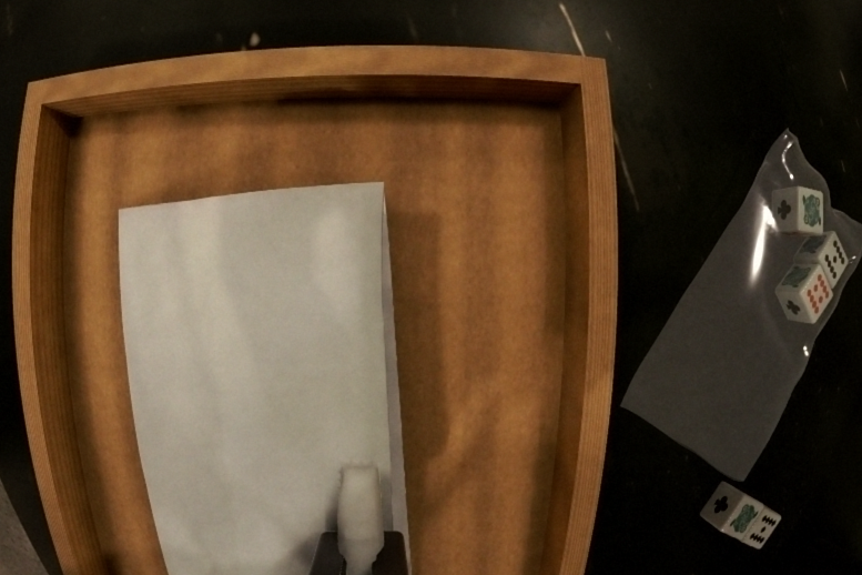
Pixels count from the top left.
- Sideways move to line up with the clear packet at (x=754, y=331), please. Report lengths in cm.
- Estimate: 12.2 centimetres to the right.
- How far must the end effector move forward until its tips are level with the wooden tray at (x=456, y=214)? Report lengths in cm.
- Still 2.9 centimetres.
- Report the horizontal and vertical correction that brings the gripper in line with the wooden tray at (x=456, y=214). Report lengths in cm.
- Shift it 2.4 centimetres to the right and 8.5 centimetres up.
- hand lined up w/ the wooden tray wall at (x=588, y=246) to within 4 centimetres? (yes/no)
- No.
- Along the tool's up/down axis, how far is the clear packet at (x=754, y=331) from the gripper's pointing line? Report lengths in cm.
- 4.9 centimetres up in the wrist view.
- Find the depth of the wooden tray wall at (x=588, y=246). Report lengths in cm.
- That's 10.9 centimetres.
